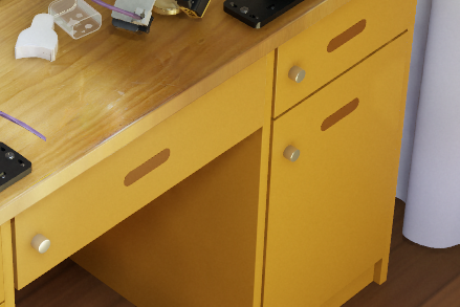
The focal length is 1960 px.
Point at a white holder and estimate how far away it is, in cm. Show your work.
Position in the image: (31, 37)
Endpoints: (18, 34), (57, 38)
Size in the image = sqrt((57 - 18)^2 + (38 - 34)^2) = 39 px
True size: about 5.4 cm
Distance from the camera = focal length * true size / size in the image = 1960 * 5.4 / 39 = 271.4 cm
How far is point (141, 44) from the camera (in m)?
2.727
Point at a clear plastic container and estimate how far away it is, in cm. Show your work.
Position in the image: (70, 8)
Endpoints: (56, 0), (93, 31)
Size in the image = sqrt((93 - 56)^2 + (31 - 0)^2) = 48 px
True size: about 6.8 cm
Distance from the camera = focal length * true size / size in the image = 1960 * 6.8 / 48 = 277.7 cm
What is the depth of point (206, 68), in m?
2.684
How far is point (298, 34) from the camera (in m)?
2.795
